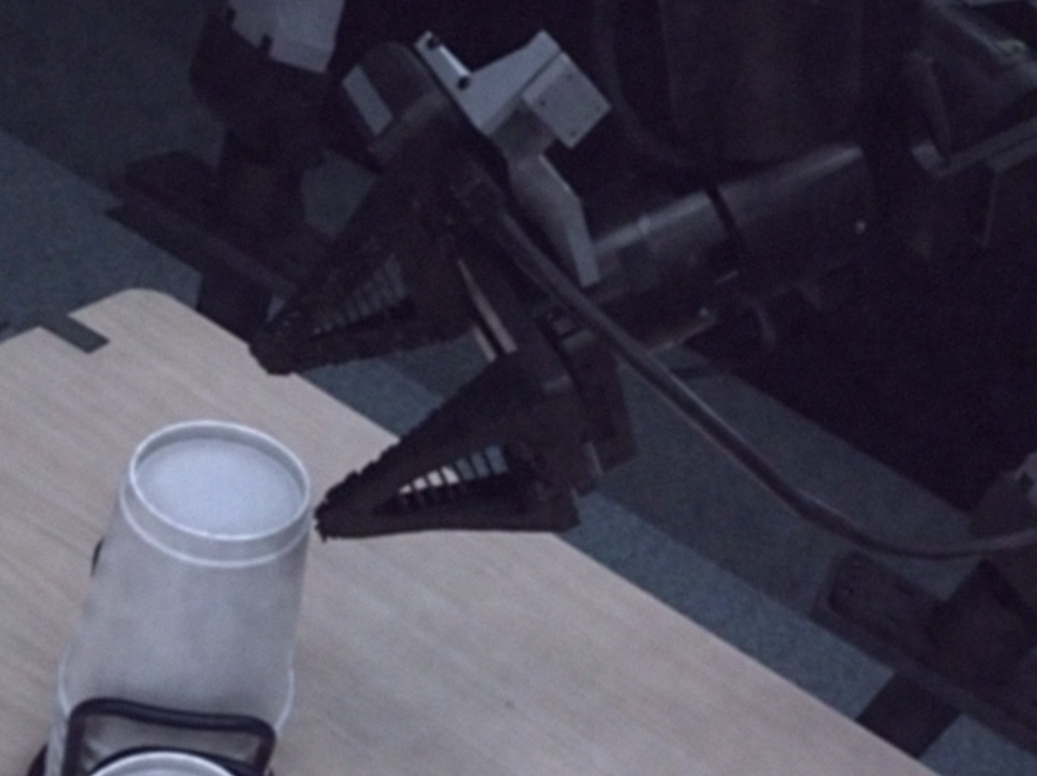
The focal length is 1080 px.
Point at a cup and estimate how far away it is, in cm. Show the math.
Position in the image: (227, 641)
Endpoints: (173, 707), (201, 422)
Size in the image = √((201 − 173)² + (707 − 422)²) = 286 px
Actual size ≈ 10.0 cm
Distance from the camera = focal length × actual size / size in the image = 1080 × 10.0 / 286 = 37.8 cm
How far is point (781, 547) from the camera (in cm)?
195.6
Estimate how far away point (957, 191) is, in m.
0.342
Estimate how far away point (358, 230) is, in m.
0.366
